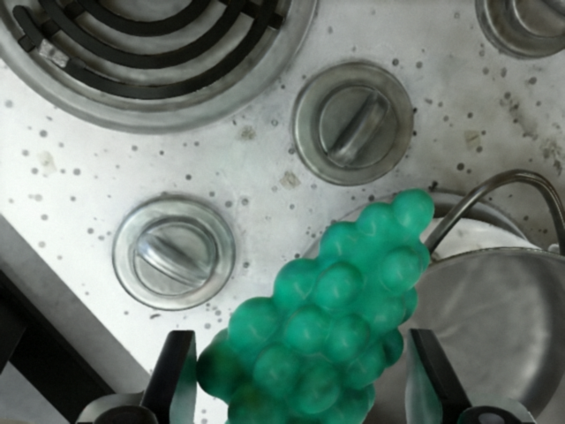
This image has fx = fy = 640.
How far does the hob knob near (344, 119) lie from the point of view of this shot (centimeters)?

26.4 centimeters

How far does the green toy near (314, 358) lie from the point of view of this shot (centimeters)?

14.9 centimeters

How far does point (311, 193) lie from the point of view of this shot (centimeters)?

28.3 centimeters

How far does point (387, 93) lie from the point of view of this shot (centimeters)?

27.0 centimeters

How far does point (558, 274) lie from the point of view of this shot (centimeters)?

26.8 centimeters

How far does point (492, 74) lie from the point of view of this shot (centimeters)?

27.8 centimeters

